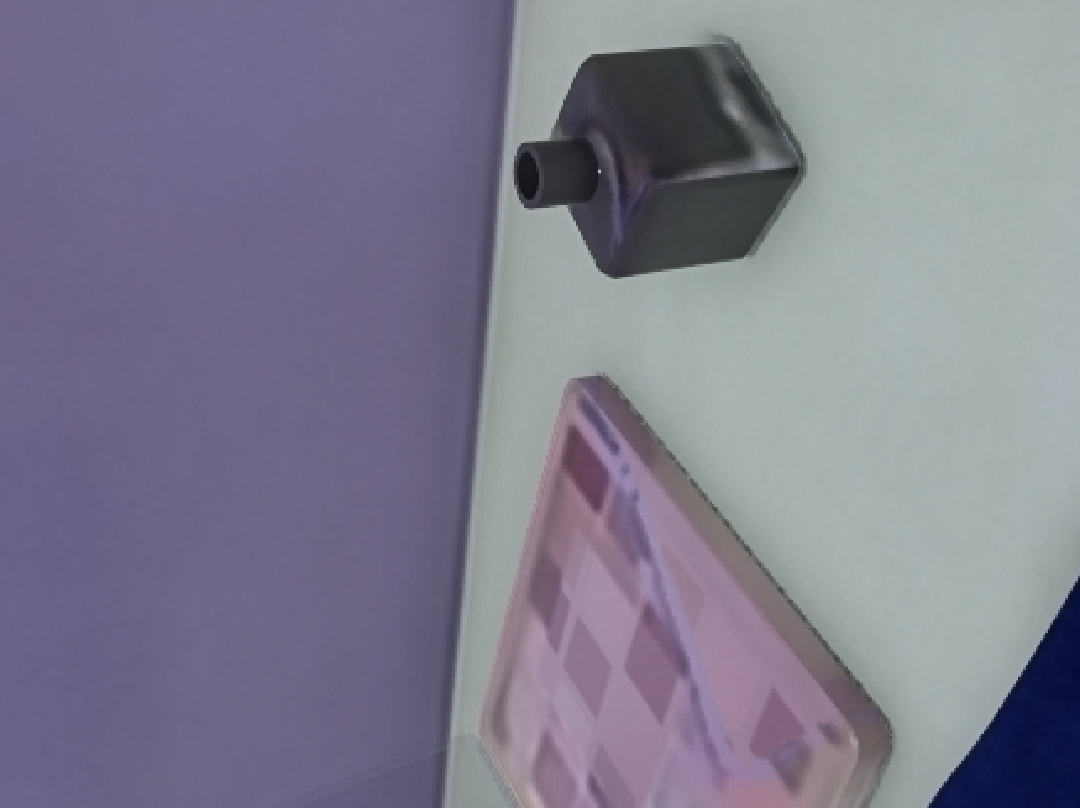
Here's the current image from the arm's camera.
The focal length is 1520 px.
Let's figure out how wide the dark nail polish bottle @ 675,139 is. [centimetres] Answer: 4.2
